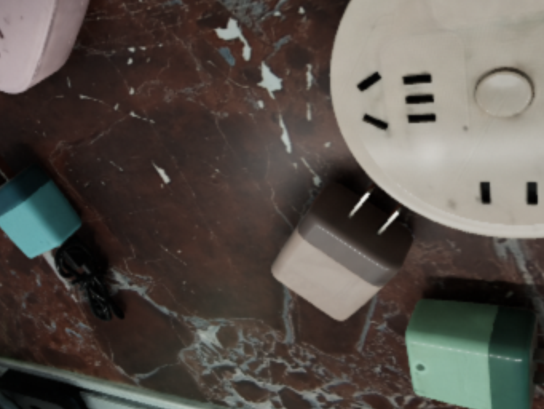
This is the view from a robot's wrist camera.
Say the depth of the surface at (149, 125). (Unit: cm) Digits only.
28.2
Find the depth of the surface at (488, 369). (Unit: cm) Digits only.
24.4
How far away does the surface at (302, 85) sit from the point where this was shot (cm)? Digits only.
23.8
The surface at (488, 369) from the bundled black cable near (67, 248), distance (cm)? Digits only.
22.5
